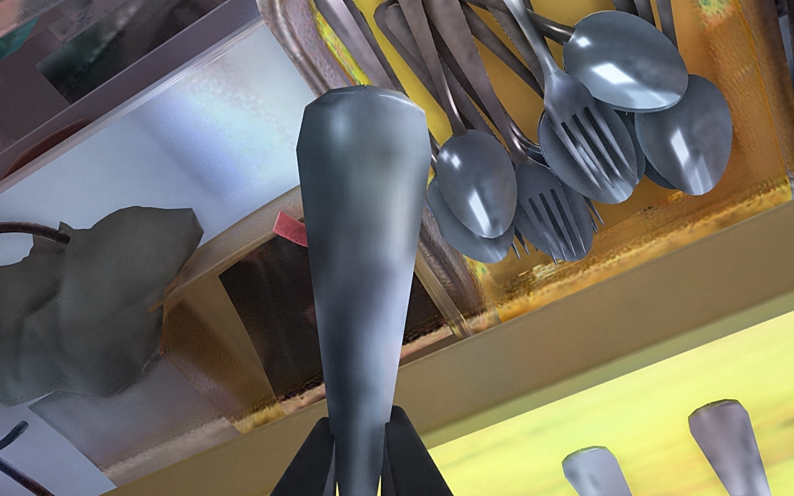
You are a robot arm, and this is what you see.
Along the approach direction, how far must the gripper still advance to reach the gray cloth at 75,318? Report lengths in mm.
Roughly 250 millimeters
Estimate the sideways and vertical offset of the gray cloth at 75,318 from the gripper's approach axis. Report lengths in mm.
189 millimeters to the left / 142 millimeters down
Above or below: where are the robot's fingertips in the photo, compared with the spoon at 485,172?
Below
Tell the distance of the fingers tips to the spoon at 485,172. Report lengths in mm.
Roughly 281 millimeters
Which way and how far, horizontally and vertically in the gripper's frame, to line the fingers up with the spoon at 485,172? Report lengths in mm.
67 millimeters to the right / 52 millimeters down
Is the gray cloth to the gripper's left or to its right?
Left
